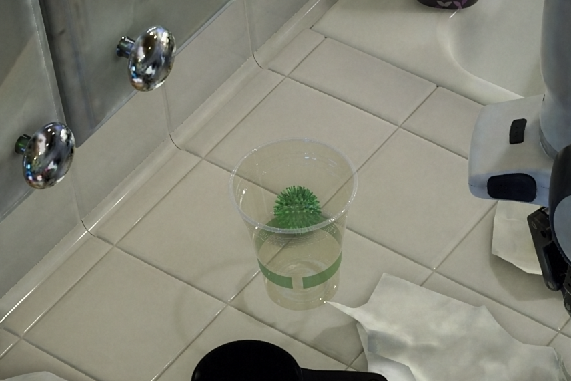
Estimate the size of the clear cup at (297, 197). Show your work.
Real size ≈ 12.5 cm
Edges: (275, 139), (335, 293)
Size in pixels = √((335 − 275)² + (293 − 139)²) = 165 px
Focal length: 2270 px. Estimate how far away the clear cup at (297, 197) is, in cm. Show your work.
Depth = focal length × real size / size in pixels = 2270 × 12.5 / 165 = 172.0 cm
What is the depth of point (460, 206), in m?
1.76
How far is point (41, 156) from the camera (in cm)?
107.0
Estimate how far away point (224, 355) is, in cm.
160.5
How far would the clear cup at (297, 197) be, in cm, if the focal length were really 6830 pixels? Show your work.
Depth = focal length × real size / size in pixels = 6830 × 12.5 / 165 = 517.4 cm
